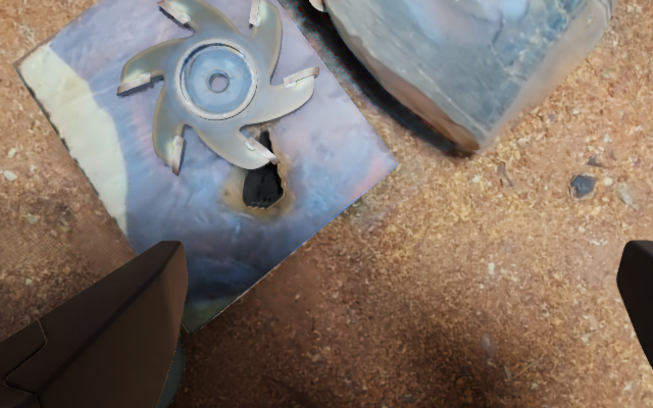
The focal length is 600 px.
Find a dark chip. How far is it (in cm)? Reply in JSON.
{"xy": [576, 190], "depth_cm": 46.0}
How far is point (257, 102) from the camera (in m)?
0.24
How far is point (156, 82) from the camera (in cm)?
24.8
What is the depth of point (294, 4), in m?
0.47
